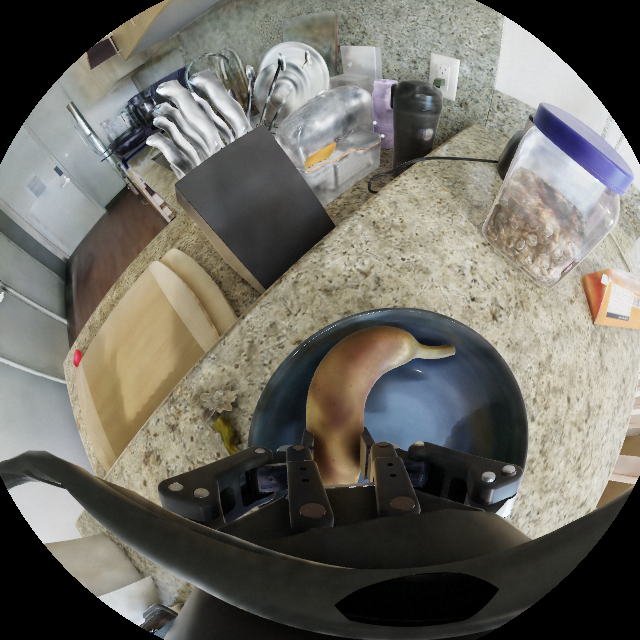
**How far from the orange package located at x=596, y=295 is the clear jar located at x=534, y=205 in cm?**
17.7

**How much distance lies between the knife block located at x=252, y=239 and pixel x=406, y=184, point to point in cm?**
21.9

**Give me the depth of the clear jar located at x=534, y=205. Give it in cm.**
14.7

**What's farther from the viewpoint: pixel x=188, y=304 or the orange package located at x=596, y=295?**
pixel x=188, y=304

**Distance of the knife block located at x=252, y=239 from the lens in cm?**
27.1

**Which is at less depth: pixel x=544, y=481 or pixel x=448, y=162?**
pixel x=544, y=481

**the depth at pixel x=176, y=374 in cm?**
32.1

